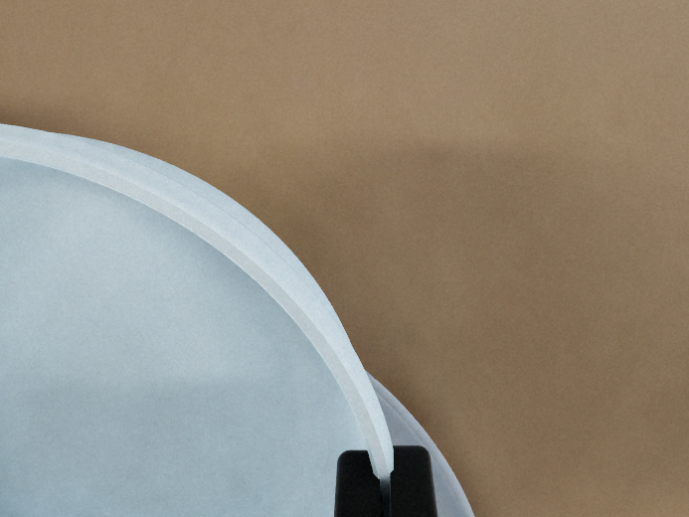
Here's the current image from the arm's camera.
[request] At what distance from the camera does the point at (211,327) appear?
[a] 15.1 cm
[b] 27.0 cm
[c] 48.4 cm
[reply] a
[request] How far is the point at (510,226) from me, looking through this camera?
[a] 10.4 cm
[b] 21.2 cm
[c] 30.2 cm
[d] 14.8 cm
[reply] b
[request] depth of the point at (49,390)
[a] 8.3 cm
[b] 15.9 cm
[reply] b
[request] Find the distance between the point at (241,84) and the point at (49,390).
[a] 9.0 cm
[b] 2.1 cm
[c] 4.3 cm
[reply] a
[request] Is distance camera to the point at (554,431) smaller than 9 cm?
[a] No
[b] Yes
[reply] a
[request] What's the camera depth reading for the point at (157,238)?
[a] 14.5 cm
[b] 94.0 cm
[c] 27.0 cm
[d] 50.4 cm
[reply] a
